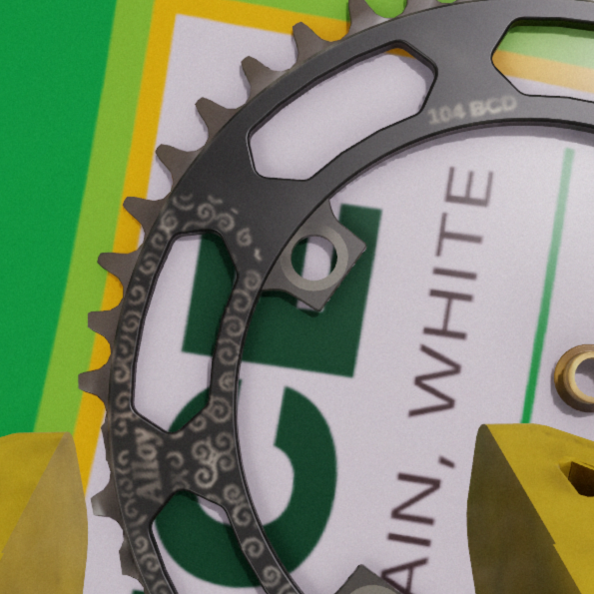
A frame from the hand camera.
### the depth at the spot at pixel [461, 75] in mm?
221 mm

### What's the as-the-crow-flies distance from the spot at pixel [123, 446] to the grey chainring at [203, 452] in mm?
16 mm

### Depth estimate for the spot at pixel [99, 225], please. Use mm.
224 mm

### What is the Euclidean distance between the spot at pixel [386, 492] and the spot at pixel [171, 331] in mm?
52 mm

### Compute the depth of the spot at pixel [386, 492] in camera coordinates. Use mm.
217 mm

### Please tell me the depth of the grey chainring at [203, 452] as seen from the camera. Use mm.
215 mm

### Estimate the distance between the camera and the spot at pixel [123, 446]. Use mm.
216 mm

